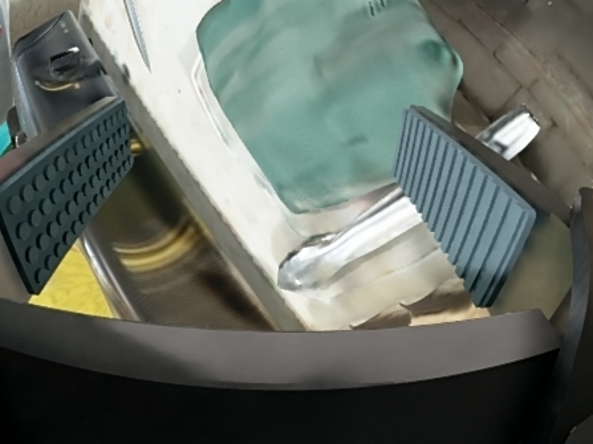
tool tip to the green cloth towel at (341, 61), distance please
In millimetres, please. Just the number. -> 67
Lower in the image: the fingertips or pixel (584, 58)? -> the fingertips
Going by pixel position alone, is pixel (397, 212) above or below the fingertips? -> below
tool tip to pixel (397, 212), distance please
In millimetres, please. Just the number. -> 91
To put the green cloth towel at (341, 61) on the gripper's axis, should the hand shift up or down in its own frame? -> up
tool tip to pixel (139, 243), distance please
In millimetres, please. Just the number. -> 217
